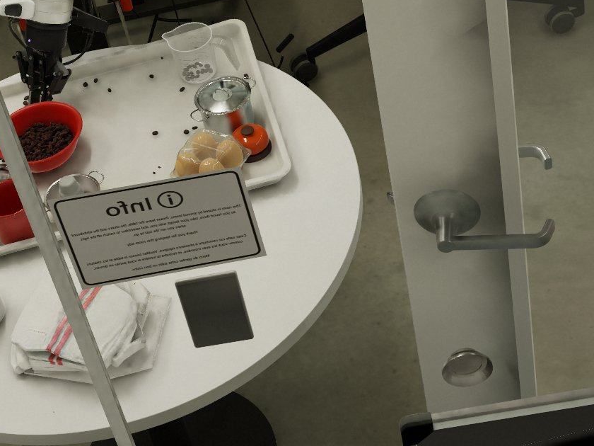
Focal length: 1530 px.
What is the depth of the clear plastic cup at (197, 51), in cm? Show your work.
Actual size ≈ 10.9 cm
Opposite edges: (174, 60), (231, 40)
Size in pixels = √((231 − 174)² + (60 − 40)²) = 60 px
Distance from the camera = focal length × actual size ÷ size in pixels = 1530 × 10.9 ÷ 60 = 277.9 cm
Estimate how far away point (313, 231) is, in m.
2.46
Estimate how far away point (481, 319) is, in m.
2.21
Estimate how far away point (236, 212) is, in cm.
167.9
